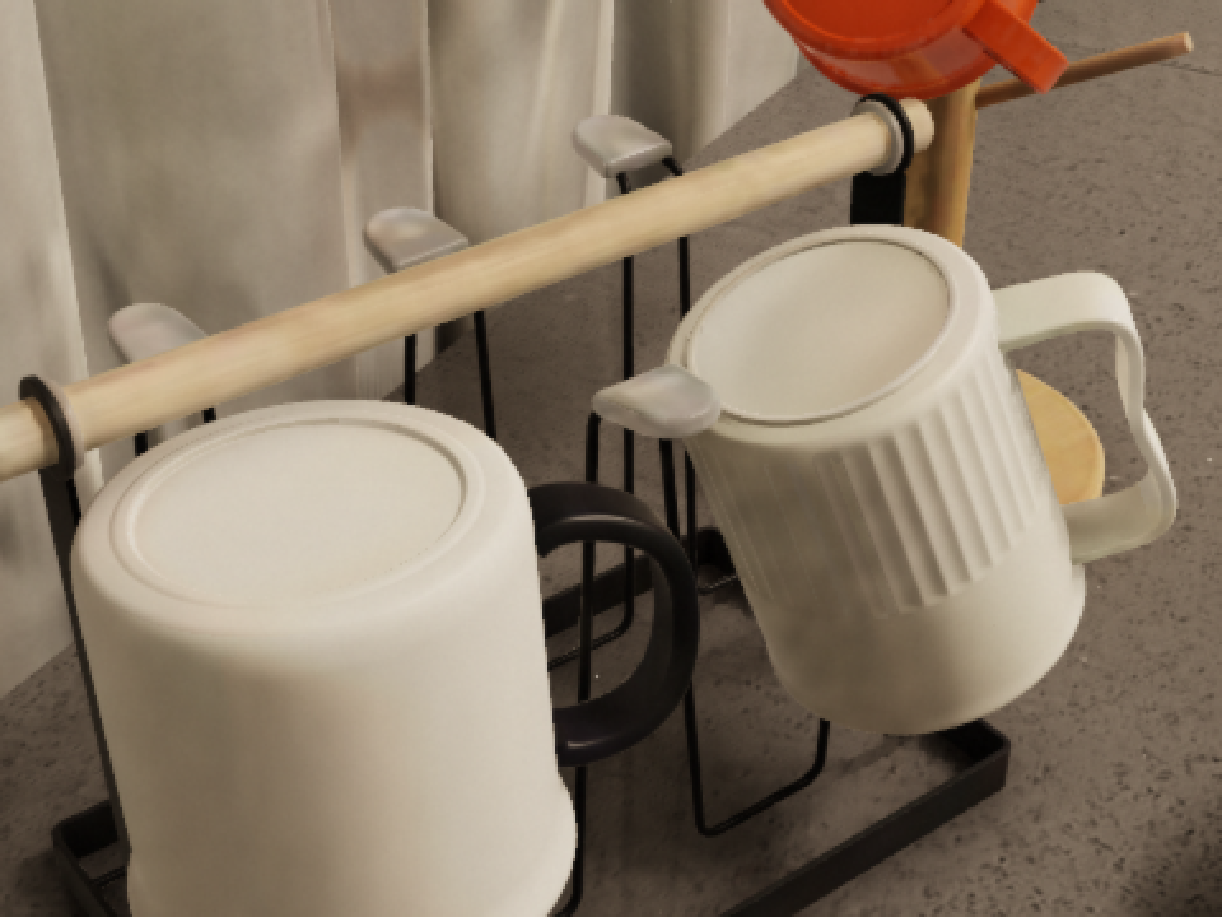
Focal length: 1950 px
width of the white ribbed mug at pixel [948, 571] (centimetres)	10.0
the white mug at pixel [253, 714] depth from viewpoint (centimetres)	33.8
